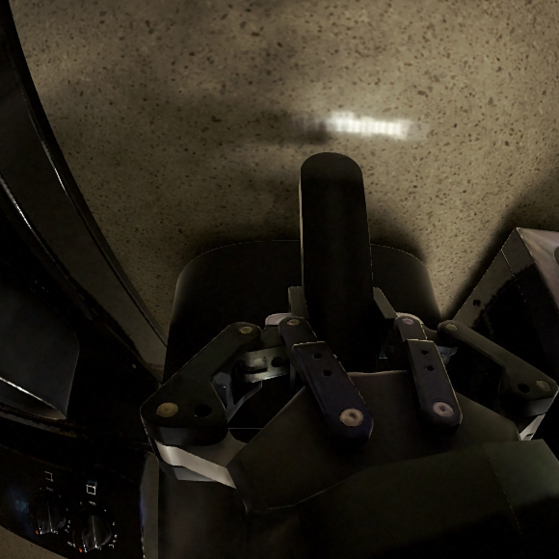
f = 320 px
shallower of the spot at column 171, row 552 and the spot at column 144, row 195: spot at column 171, row 552
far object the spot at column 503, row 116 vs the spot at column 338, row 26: spot at column 503, row 116
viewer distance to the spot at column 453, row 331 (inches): 5
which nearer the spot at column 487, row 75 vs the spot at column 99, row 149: spot at column 487, row 75
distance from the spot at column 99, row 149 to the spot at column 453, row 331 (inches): 10
